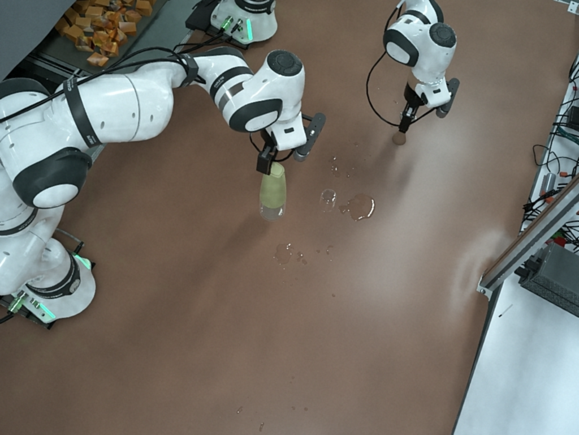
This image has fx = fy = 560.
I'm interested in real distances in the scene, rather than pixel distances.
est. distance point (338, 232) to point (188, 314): 0.5 meters
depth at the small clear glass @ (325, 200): 1.6 meters
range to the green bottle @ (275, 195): 1.5 meters
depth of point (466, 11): 2.0 meters
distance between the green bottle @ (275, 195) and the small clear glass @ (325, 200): 0.2 meters
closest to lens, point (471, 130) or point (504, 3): point (471, 130)
